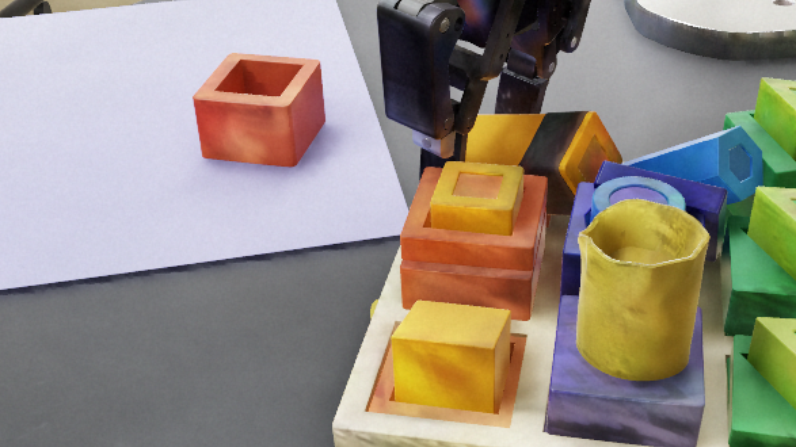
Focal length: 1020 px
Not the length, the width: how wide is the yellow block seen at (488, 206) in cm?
~3.6 cm
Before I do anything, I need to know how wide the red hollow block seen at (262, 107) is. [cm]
~7.6 cm
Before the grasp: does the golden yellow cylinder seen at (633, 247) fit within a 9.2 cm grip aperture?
yes
